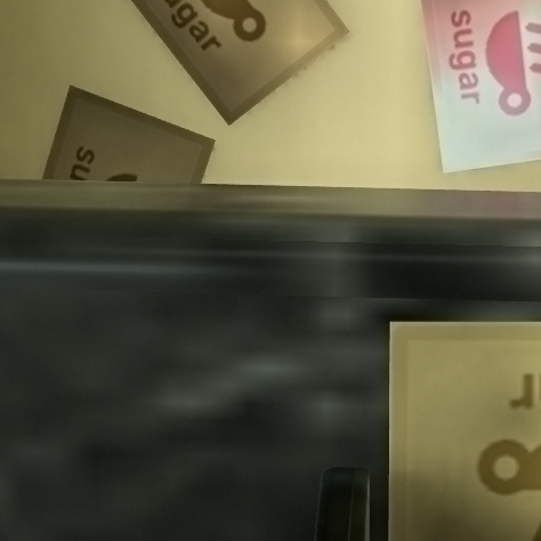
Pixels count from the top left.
So how far away from us is the spot at (138,433) in this picture? ~17.1cm
How far away from the viewer does the spot at (139,485) sit? ~17.3cm
Calculate the distance from the spot at (352,409) to the spot at (139,485). ~3.6cm
which of the spot at (337,77) and the spot at (352,409) does the camera see from farther away the spot at (337,77)
Estimate depth: the spot at (155,392). ~17.0cm
I'm checking: the spot at (502,357) further than 20cm from the camera? (Y/N) N
What distance is the spot at (430,319) from the camera at? ~16.3cm
